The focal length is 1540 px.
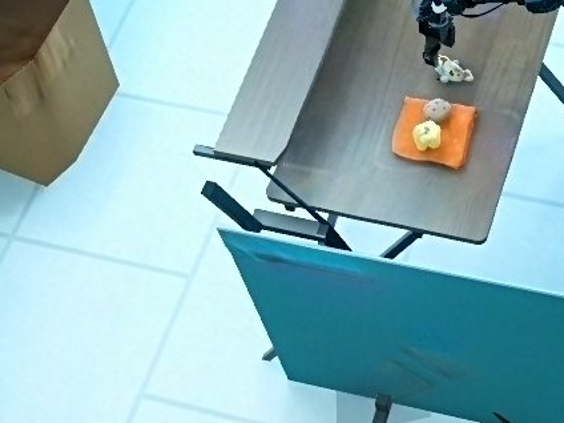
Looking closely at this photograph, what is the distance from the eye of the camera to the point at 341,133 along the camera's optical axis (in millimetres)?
3090

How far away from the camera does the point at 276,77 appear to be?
3030 millimetres

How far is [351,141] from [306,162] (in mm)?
101

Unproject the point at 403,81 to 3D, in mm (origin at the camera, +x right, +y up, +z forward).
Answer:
(249, 265, 3143)

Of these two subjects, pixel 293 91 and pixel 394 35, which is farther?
pixel 394 35

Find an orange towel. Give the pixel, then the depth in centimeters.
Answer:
(450, 132), 303.9 centimeters

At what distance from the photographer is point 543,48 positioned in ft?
10.306

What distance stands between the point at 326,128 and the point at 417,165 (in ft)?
0.686

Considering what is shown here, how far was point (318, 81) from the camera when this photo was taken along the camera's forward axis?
3.175 metres

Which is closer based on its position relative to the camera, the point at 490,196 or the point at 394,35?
the point at 490,196

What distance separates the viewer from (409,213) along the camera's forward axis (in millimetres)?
2958

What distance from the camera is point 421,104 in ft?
10.119

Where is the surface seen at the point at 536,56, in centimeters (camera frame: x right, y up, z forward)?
(52.0, 31.6, 313.2)

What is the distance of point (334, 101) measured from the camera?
3139 millimetres

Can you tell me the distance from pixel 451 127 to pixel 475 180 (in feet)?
0.428

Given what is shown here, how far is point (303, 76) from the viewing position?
118.96 inches

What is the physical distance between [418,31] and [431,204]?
0.442m
